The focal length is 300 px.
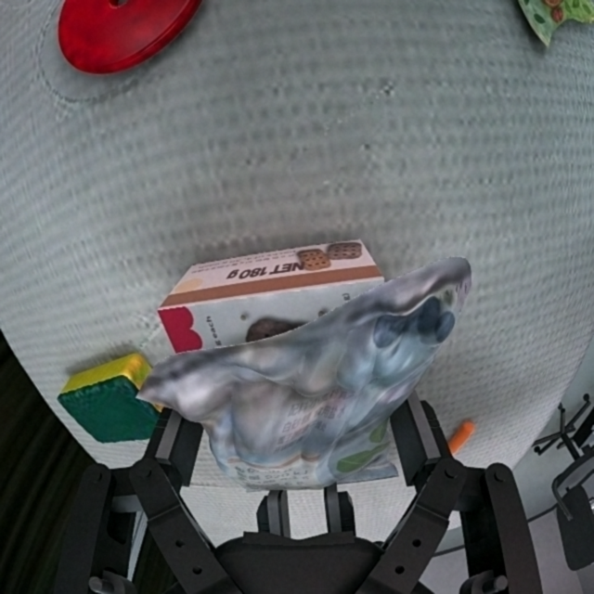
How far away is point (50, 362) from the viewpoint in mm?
209

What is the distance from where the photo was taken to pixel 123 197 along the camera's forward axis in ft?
0.47

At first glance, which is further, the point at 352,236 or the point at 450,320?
the point at 352,236

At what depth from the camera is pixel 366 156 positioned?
5.31 inches

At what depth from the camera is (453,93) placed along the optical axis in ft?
0.38

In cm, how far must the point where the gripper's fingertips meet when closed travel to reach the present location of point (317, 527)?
40.7

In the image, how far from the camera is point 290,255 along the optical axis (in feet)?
0.48

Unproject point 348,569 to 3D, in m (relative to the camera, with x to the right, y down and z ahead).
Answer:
(0.013, 0.071, 0.053)

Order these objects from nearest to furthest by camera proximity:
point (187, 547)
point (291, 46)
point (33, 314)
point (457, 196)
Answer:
point (187, 547), point (291, 46), point (457, 196), point (33, 314)

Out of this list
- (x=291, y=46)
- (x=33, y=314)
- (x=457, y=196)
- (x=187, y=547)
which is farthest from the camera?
(x=33, y=314)

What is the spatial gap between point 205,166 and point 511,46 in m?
0.19

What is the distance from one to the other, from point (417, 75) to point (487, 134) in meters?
0.05

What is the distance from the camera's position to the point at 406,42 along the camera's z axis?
0.10 metres

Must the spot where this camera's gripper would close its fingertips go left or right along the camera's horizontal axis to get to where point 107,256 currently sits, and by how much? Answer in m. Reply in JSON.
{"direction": "left", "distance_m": 0.121}

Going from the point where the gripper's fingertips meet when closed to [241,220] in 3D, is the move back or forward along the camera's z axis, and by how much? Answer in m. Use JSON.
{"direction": "forward", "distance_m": 0.025}

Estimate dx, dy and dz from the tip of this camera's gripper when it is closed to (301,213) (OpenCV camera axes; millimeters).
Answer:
(2, -87, 23)

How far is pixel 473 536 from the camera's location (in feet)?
0.22

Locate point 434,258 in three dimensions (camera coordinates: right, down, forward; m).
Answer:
(0.081, -0.023, 0.160)

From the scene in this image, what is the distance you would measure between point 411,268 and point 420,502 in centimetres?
12.7

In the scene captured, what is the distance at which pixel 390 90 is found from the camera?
11.7 centimetres

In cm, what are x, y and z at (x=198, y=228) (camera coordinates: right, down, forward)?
(-5.4, -3.7, 15.4)

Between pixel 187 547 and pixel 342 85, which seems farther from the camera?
pixel 342 85

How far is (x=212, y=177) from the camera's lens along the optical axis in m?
0.14

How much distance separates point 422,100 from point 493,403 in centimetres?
25.9

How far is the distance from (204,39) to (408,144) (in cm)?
11.9

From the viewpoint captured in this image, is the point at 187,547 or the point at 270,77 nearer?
the point at 187,547
